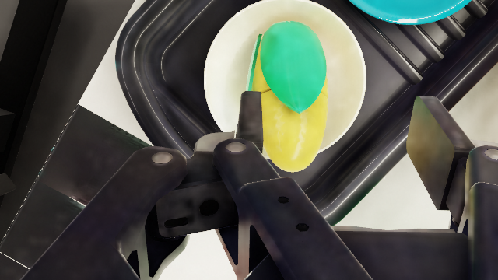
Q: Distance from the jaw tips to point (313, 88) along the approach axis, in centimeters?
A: 5.5
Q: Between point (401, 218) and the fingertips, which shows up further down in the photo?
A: point (401, 218)
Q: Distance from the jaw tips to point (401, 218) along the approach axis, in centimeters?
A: 7.9
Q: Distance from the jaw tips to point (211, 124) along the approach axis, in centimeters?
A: 9.6
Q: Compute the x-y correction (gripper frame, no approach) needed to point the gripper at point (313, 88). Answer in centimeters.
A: left 0.1 / down 1.4
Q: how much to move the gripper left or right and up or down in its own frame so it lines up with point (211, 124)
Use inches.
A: left 2.1 / down 2.1
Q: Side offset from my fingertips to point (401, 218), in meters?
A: right 0.061
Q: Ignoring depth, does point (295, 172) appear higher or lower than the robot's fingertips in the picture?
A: lower
